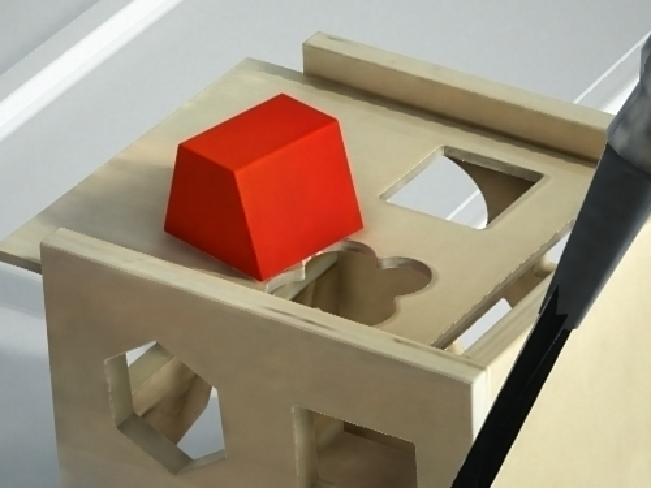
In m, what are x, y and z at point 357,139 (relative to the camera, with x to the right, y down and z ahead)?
(0.009, -0.030, 1.194)

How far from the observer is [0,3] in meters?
1.551

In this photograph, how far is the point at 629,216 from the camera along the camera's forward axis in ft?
1.753

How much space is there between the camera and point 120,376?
1.143 metres

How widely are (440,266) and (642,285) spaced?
5.6 centimetres

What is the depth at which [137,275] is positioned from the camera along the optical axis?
3.649 feet

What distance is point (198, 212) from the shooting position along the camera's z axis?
113.7 centimetres

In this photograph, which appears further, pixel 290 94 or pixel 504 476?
pixel 290 94

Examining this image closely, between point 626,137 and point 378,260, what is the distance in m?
0.603

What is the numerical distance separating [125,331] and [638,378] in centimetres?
14.4

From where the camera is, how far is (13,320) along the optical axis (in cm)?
136.0

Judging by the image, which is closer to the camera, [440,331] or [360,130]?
[440,331]

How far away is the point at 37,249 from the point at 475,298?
12.6 cm

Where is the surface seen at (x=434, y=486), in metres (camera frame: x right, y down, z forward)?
(0.029, 0.064, 1.085)

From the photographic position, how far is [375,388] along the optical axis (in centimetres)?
108.1

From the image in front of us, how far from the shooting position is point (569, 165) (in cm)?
117.7

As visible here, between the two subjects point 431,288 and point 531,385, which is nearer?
point 531,385

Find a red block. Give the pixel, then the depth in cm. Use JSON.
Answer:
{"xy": [289, 204], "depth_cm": 113.1}
